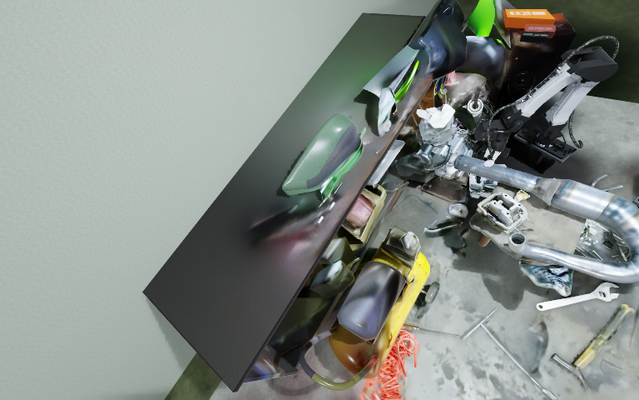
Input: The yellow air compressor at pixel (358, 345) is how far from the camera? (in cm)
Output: 95.3
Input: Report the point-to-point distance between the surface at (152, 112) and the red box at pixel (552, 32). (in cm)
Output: 150.1
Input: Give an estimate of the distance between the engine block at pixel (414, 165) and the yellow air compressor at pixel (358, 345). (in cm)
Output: 78.6
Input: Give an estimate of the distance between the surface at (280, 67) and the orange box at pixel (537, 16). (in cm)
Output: 107.4
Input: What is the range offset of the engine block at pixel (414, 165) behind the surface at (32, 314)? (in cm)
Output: 51.1
